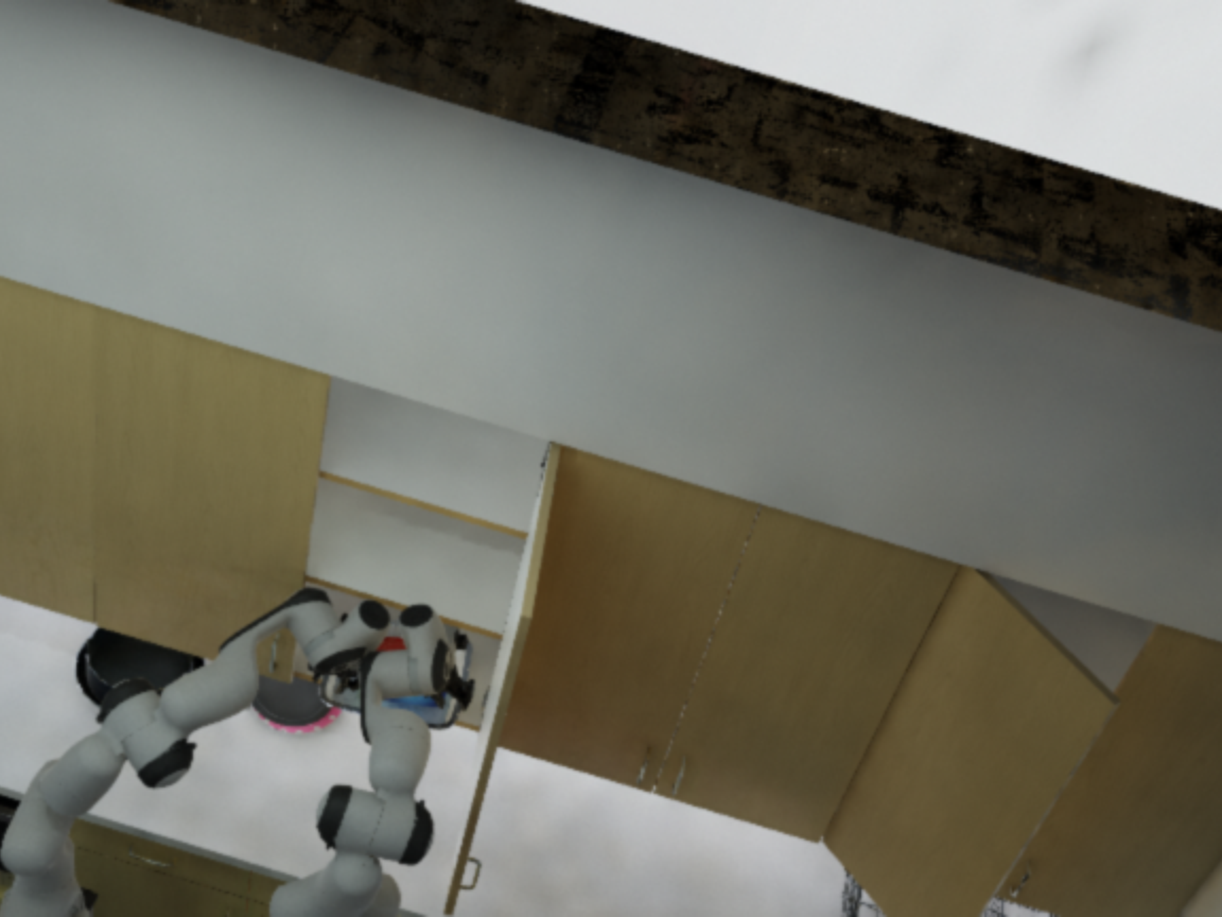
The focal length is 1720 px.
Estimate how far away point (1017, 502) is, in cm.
302.6
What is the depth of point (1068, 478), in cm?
297.0
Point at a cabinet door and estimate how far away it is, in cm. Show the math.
Location: (807, 682)
Edge pixels: (708, 641), (886, 708)
Size in pixels = sqrt((886 - 708)**2 + (708 - 641)**2) = 190 px
Actual size ~ 38.2 cm
Depth = focal length * actual size / size in pixels = 1720 * 38.2 / 190 = 345.8 cm
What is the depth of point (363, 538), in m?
3.699
